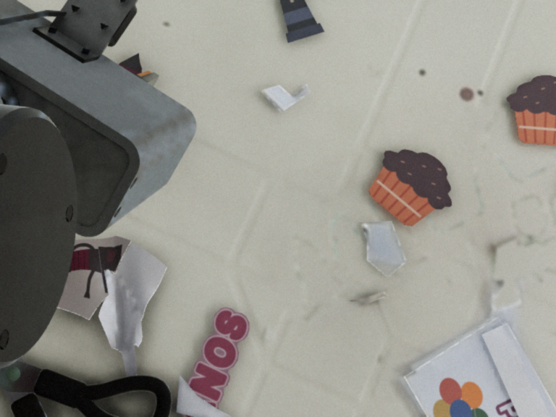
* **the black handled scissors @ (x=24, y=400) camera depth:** 44 cm
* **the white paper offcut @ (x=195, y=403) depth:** 46 cm
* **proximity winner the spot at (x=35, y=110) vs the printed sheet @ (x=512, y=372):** The spot at (x=35, y=110)
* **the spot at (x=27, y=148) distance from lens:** 19 cm
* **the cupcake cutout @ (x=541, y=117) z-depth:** 54 cm
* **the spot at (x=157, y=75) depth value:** 49 cm
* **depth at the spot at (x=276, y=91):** 52 cm
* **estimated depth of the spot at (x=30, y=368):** 45 cm
